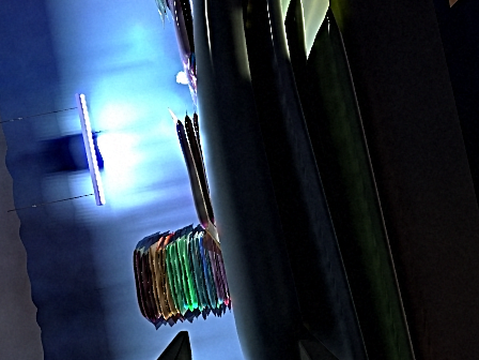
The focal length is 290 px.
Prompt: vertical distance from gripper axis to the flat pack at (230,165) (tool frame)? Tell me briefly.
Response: Should be 2.4 inches up.

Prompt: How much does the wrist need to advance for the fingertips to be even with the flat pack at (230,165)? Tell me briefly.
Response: 0.5 inches along the approach axis.

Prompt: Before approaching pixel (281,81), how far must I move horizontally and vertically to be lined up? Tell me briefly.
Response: Roughly 0.7 inches right and 3.4 inches up.

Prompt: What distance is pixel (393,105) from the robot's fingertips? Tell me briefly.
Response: 3.8 inches, roughly.

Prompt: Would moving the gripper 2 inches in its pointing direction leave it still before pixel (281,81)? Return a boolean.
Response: False

